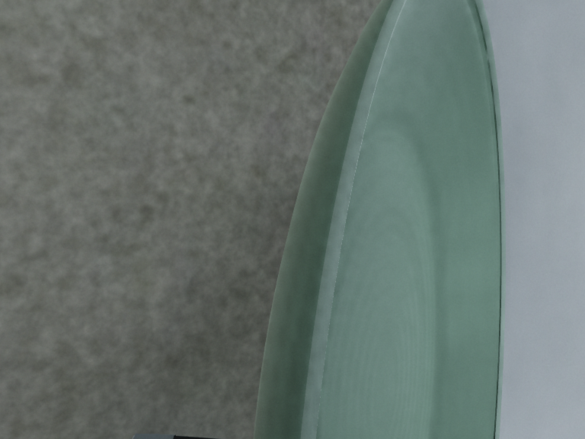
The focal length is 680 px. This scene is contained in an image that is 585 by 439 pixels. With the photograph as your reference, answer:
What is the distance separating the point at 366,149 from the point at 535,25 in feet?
0.802

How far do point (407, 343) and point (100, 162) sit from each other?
0.094 m

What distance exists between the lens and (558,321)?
377 millimetres

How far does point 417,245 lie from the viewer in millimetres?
174

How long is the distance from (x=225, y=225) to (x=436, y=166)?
0.217ft

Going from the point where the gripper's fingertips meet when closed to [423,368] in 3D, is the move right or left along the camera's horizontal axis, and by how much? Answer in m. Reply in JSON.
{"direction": "right", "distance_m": 0.038}

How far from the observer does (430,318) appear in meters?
0.194

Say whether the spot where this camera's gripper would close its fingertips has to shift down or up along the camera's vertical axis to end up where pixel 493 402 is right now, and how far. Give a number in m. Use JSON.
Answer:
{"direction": "down", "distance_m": 0.025}

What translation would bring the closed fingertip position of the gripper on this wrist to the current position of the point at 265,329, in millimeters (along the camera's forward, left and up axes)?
(127, 7, 0)

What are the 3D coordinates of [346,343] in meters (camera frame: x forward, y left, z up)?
(0.124, -0.010, -0.023)

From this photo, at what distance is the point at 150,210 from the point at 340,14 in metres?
0.087

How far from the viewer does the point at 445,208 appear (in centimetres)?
19.3

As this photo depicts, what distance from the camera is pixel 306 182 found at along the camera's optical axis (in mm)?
80

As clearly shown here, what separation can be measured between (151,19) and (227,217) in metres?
0.060

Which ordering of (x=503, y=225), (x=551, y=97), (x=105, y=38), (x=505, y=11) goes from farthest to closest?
(x=551, y=97) > (x=505, y=11) > (x=503, y=225) > (x=105, y=38)

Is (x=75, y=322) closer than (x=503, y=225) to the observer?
Yes

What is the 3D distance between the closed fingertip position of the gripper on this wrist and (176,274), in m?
0.115

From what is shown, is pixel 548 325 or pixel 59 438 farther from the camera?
pixel 548 325

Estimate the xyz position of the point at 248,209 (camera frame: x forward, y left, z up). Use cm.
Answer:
(20.9, 1.3, 0.3)

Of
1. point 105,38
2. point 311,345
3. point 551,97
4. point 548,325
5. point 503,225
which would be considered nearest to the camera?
point 311,345

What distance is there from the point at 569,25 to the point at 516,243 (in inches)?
4.60

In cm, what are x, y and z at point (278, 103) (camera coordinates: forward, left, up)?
(20.9, 0.4, 3.6)

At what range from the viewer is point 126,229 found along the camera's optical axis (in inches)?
7.51

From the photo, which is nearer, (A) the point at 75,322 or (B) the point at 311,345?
(B) the point at 311,345

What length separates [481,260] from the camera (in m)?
0.215

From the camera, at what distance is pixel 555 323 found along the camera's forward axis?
37.5cm

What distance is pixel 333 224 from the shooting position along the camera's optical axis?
2.68 inches
